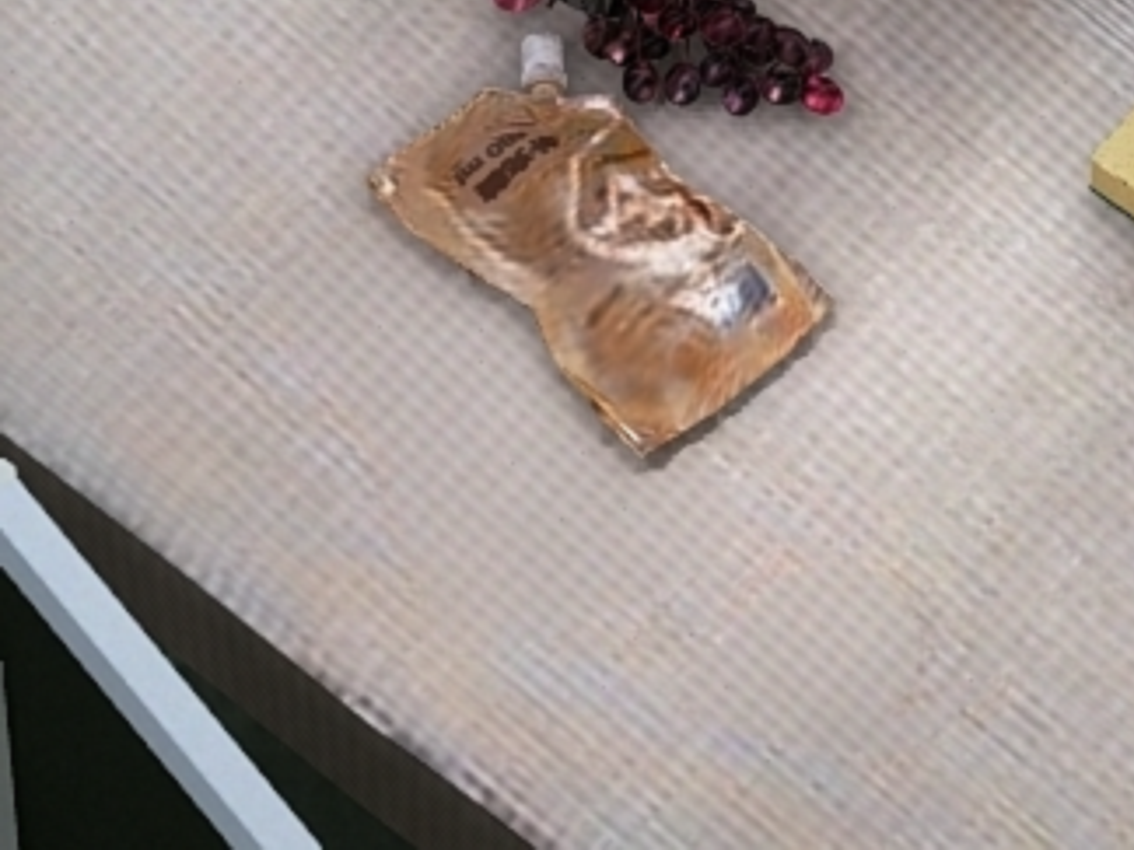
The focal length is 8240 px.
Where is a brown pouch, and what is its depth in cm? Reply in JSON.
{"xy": [663, 271], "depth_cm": 358.0}
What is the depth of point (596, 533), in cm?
355.1
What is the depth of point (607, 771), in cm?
350.2
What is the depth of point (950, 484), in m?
3.576
